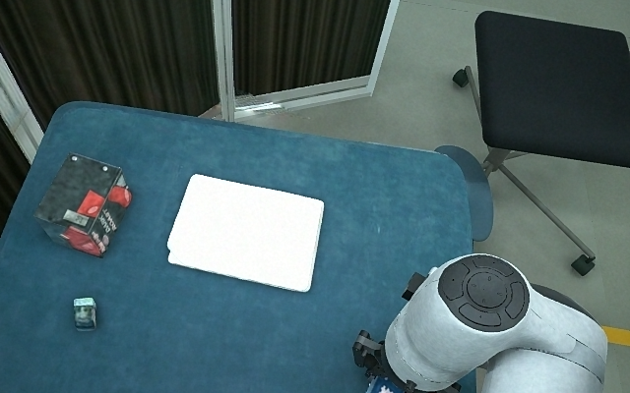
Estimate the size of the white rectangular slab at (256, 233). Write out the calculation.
True size ≈ 22.0 cm
Opposite edges: (177, 216), (316, 247)
Apparent size = √((316 - 177)² + (247 - 216)²) = 142 px
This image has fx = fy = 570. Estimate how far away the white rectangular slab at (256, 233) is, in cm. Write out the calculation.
Depth = focal length · true size / apparent size = 570 · 22.0 / 142 = 88.3 cm
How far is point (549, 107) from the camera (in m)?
1.387
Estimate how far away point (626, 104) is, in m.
1.423
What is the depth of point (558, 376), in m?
0.465
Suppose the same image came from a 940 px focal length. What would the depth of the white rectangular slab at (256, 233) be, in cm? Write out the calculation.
Depth = focal length · true size / apparent size = 940 · 22.0 / 142 = 145.6 cm
